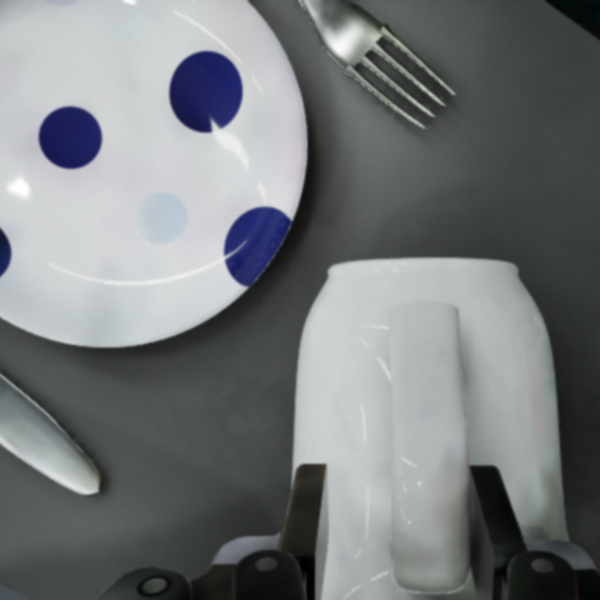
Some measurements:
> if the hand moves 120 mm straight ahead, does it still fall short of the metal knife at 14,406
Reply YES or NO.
NO
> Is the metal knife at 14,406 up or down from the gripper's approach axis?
It's down in the gripper's frame.
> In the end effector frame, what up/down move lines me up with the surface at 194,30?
Approximately 115 mm up.
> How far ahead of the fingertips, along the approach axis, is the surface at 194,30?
Looks like 121 mm.
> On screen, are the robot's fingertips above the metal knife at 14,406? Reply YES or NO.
NO.
